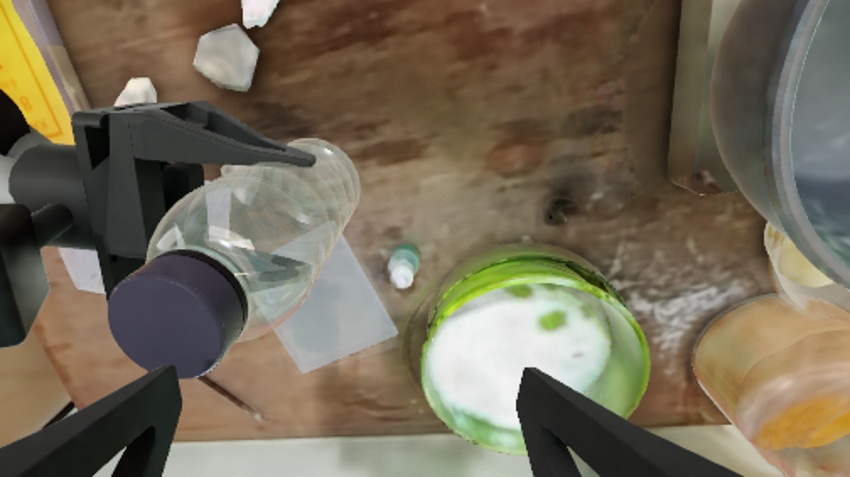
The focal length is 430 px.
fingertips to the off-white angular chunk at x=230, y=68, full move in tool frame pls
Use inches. 3.5 inches to the left, 2.7 inches up and 9.6 inches forward to get there.
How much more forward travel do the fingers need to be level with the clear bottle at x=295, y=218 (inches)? 2.8 inches along the approach axis.
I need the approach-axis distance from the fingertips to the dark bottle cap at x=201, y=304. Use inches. I'd say 0.8 inches.
